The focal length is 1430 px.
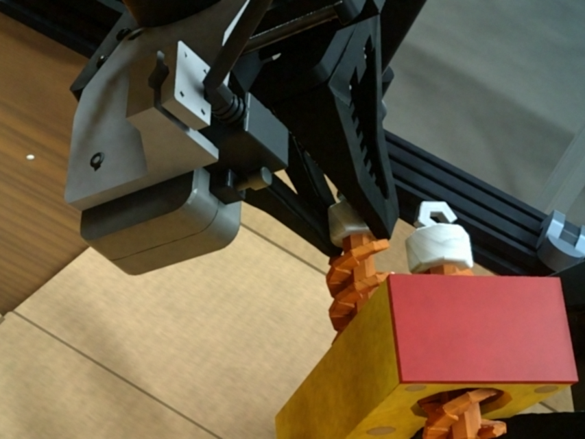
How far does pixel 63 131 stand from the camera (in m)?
0.697

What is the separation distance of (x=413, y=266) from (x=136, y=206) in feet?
0.287

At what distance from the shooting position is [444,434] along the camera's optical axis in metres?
0.409

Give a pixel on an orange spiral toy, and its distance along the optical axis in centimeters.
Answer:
[428,239], 42.6 centimeters

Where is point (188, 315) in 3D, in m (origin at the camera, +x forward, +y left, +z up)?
(0.600, 0.044, -0.041)

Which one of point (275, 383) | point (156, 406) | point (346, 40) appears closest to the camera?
point (346, 40)

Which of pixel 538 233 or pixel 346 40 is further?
pixel 538 233

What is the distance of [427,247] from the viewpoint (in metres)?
0.425

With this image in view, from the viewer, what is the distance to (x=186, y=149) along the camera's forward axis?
380mm

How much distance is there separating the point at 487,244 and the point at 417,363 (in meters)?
0.387

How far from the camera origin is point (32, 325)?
0.544 m

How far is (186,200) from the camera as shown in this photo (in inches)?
15.22

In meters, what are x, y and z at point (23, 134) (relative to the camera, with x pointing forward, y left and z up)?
(0.679, 0.128, 0.041)

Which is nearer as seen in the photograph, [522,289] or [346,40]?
[522,289]

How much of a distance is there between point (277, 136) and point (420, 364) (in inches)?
2.92

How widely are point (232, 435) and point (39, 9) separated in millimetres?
320

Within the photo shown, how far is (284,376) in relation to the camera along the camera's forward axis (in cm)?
59.5

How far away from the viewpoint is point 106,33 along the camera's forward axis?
2.500 ft
